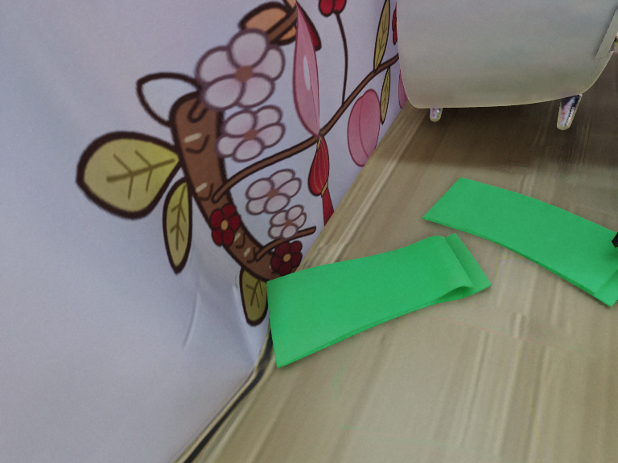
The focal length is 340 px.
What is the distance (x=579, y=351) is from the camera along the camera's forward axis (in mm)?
205

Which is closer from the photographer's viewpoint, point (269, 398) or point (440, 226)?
point (269, 398)

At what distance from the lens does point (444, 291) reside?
0.241 metres

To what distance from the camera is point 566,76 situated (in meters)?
0.269

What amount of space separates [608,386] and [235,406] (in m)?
0.217

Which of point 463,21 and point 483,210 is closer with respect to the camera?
point 463,21

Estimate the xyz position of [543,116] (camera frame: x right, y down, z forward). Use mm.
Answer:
(244, -119, 358)

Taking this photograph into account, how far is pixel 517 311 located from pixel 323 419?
5.67 inches

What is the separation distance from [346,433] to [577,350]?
0.481 feet

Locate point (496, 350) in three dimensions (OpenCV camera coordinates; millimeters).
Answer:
(117, 74, 215)

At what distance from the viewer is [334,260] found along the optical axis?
0.285 metres

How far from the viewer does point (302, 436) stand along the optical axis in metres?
0.203

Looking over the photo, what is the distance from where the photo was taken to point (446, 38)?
26.4cm

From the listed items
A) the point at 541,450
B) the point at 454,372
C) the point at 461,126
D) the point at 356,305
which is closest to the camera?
the point at 541,450

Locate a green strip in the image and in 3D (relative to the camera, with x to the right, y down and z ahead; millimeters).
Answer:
(549, 245), at (176, 10, 253)

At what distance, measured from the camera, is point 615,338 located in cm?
20.6

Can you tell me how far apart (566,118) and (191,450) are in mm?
408

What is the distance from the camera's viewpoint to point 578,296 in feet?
0.746
